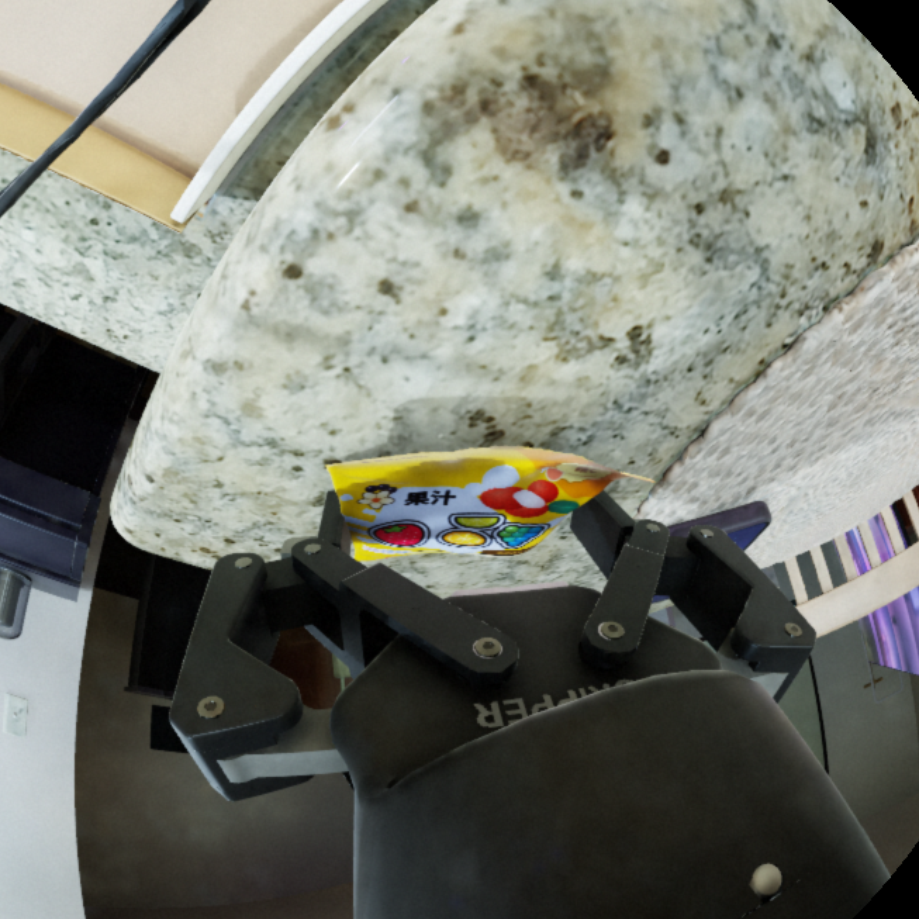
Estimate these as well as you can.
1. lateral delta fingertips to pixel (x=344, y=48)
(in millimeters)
Should be 46 mm to the left.
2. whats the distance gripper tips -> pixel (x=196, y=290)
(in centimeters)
17.4 cm in a straight line.
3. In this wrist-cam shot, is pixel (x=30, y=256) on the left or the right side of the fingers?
I'd say left.
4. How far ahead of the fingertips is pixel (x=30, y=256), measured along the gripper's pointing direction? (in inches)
Roughly 1.8 in ahead of the tips.
